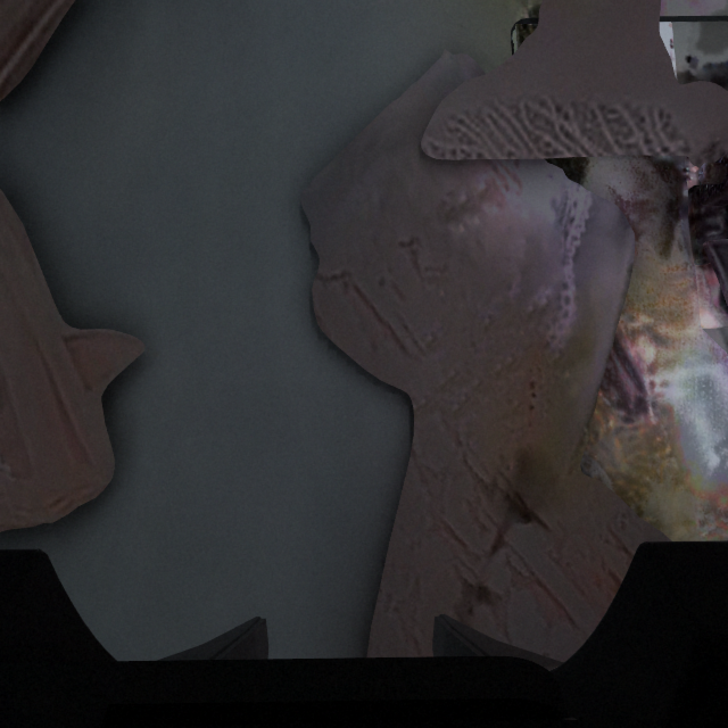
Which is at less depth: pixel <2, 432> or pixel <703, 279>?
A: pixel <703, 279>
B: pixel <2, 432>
B
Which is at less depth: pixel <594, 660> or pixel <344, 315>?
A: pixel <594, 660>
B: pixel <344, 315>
A
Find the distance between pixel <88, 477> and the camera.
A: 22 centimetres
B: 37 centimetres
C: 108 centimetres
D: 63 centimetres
A
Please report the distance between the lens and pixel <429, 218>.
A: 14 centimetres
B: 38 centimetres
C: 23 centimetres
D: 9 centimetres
C
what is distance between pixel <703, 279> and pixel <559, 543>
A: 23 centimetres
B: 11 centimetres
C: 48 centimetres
B
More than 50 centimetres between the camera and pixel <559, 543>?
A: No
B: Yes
A
